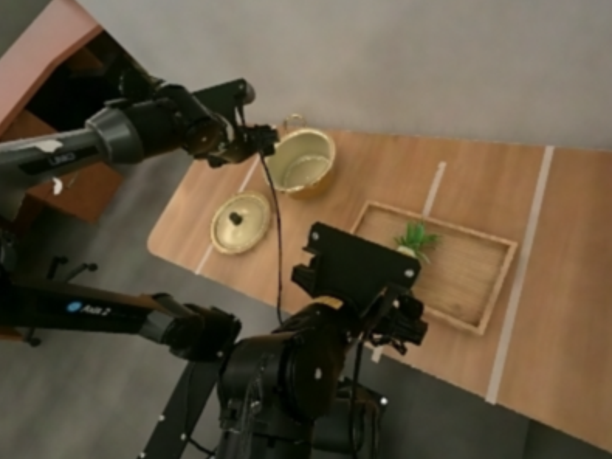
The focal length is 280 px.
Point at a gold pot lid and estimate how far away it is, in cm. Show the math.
Position in the image: (253, 213)
Edge pixels: (214, 247), (264, 197)
Size in the image = √((264 − 214)² + (247 − 197)²) = 71 px
Real size ≈ 16.8 cm
Distance from the camera = focal length × real size ÷ size in the image = 280 × 16.8 ÷ 71 = 66.3 cm
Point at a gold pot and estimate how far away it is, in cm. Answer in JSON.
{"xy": [292, 166], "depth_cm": 67.6}
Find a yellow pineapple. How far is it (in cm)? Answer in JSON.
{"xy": [409, 247], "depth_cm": 45.2}
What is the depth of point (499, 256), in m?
0.443
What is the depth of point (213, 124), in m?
0.350
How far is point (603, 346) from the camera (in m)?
0.370
